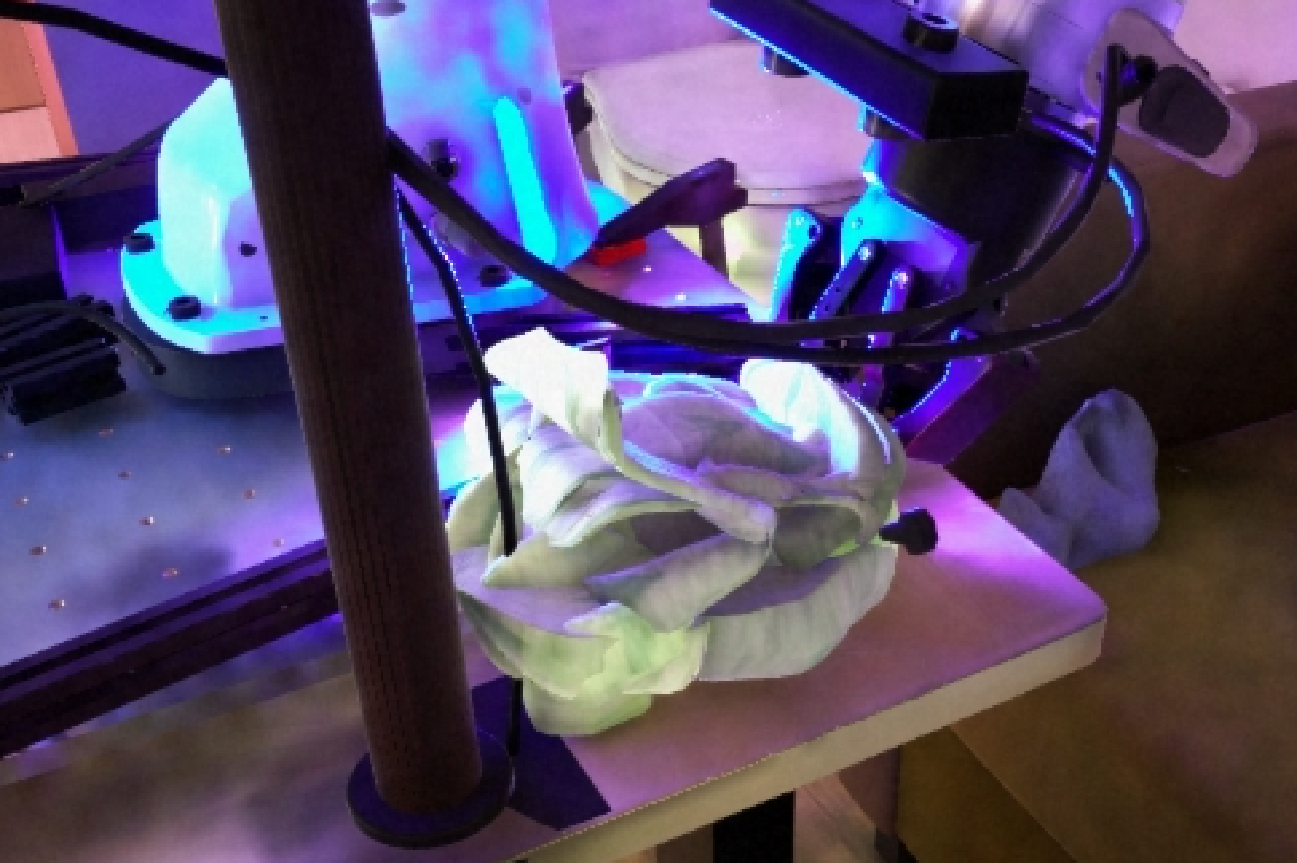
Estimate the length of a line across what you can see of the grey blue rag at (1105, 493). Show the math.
Physical size ≈ 10.1 cm
Edge pixels: (1053, 446), (1151, 535)
Size in the image = √((1151 − 1053)² + (535 − 446)²) = 132 px
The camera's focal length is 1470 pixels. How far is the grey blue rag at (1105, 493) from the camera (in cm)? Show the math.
Depth = focal length × physical size ÷ size in the image = 1470 × 10.1 ÷ 132 = 112.5 cm
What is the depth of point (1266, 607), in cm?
102.1
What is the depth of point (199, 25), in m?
1.973
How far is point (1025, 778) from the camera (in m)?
1.074
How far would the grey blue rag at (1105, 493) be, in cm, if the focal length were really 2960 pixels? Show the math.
Depth = focal length × physical size ÷ size in the image = 2960 × 10.1 ÷ 132 = 226.5 cm
